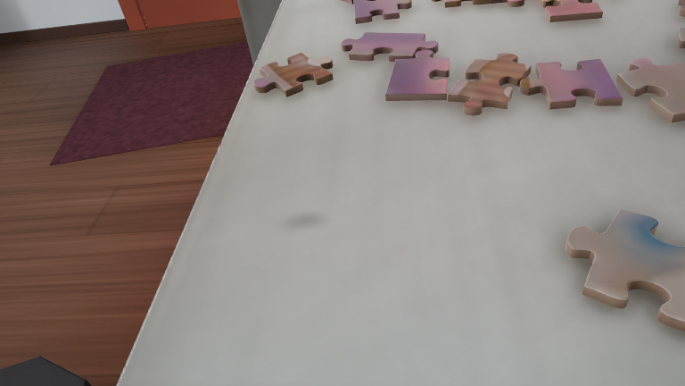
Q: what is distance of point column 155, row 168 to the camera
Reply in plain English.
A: The range from the camera to point column 155, row 168 is 145cm.
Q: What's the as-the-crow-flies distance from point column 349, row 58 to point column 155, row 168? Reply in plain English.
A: Taking depth into account, point column 349, row 58 and point column 155, row 168 are 139cm apart.
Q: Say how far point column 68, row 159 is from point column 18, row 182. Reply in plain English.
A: The distance of point column 68, row 159 from point column 18, row 182 is about 14cm.
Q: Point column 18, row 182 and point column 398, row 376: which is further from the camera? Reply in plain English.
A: When point column 18, row 182 and point column 398, row 376 are compared by camera distance, the farther is point column 18, row 182.
